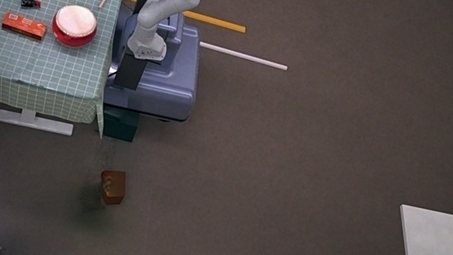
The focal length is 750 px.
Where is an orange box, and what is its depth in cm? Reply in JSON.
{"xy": [24, 26], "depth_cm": 405.8}
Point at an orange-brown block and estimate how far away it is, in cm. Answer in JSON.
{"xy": [114, 191], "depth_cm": 439.2}
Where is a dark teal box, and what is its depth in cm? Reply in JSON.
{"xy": [117, 123], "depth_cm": 460.1}
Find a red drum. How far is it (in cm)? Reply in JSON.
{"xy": [65, 27], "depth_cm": 402.1}
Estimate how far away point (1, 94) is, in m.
3.997
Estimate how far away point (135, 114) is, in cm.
466.0
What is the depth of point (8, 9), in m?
4.146
